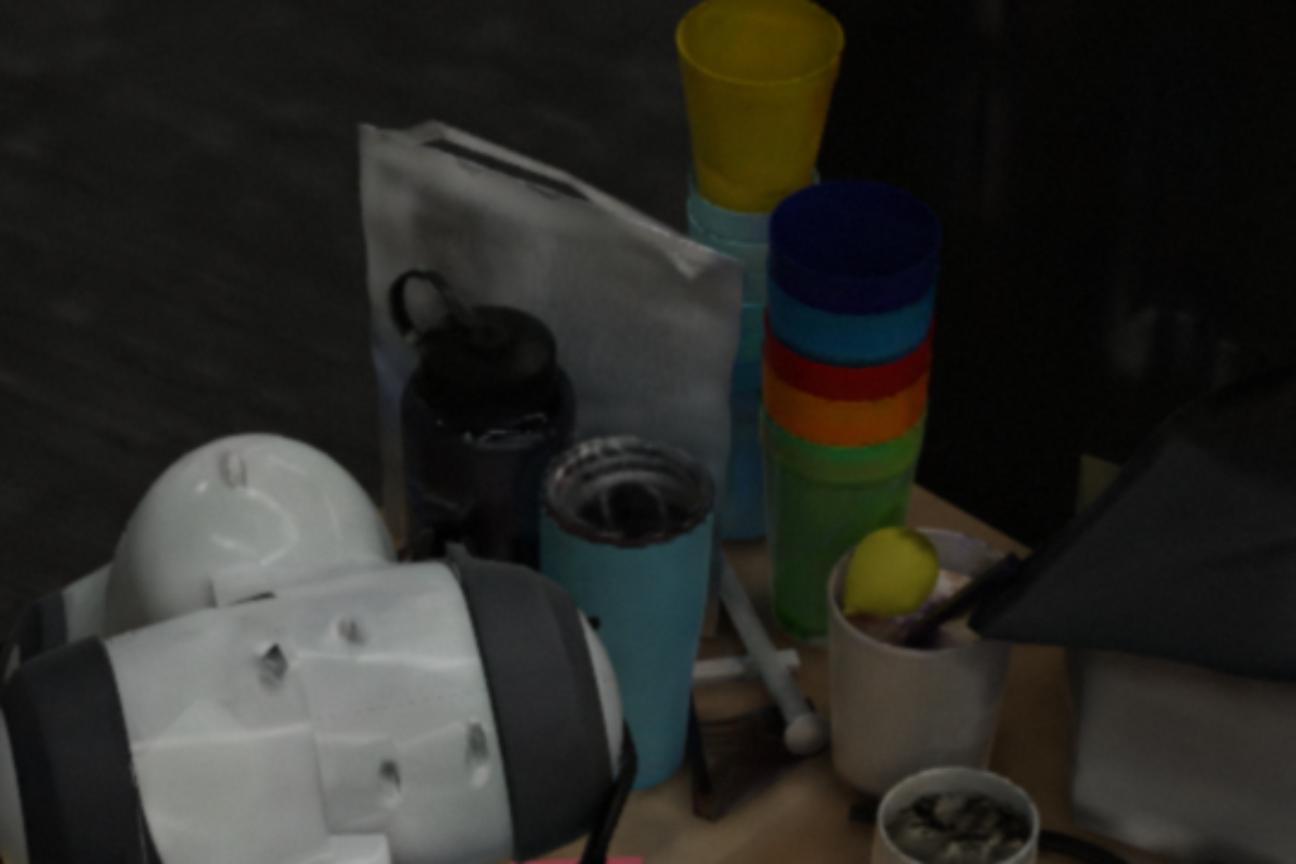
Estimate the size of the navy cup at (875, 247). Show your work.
Real size ~ 9.3 cm
Endpoints: (768, 247), (939, 247)
Size in pixels = 939 - 768 = 171 px
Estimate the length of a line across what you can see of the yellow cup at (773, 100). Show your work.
Real size ~ 7.5 cm
Endpoints: (687, 108), (831, 95)
Size in pixels = sqrt((831 - 687)**2 + (108 - 95)**2) = 145 px
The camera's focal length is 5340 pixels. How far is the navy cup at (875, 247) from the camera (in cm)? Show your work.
Depth = focal length * real size / size in pixels = 5340 * 9.3 / 171 = 290.4 cm
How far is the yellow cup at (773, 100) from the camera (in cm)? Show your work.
Depth = focal length * real size / size in pixels = 5340 * 7.5 / 145 = 276.2 cm
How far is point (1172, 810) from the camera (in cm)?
274.3
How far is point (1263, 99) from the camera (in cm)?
304.8
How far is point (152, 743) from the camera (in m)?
1.78
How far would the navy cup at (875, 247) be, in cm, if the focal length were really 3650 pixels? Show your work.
Depth = focal length * real size / size in pixels = 3650 * 9.3 / 171 = 198.5 cm
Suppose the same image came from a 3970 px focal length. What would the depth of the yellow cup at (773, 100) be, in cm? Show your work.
Depth = focal length * real size / size in pixels = 3970 * 7.5 / 145 = 205.3 cm
